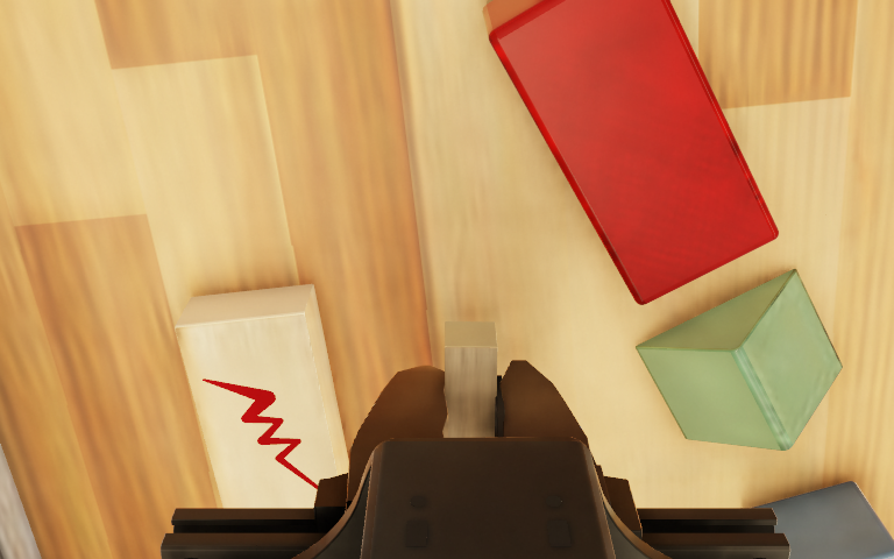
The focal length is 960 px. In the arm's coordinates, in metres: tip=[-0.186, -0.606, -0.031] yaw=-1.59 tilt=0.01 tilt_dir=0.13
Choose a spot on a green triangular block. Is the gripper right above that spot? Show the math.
Green triangular block: at (768, 389)
Going straight down, the gripper lands at: (466, 343)
Offset right in the picture ~ 0.064 m
Offset up in the picture ~ -0.001 m
Picture right, in the arm's axes = (cos(yaw), sin(yaw)) = (cos(-1.59), sin(-1.59)) = (-0.019, -1.000)
Picture up, in the arm's axes = (-sin(yaw), cos(yaw)) = (1.000, -0.019)
Move = offset right * picture right + offset up * picture up = 0.064 * (-0.019, -1.000) + (-0.001) * (1.000, -0.019) = (-0.002, -0.064) m
Target = tip + move = (-0.186, -0.606) + (-0.002, -0.064) = (-0.188, -0.670) m
Distance to move = sqrt((-0.002)**2 + (-0.064)**2) = 0.064 m
Lined up (within 0.02 m)? 0.064 >= 0.02, so no
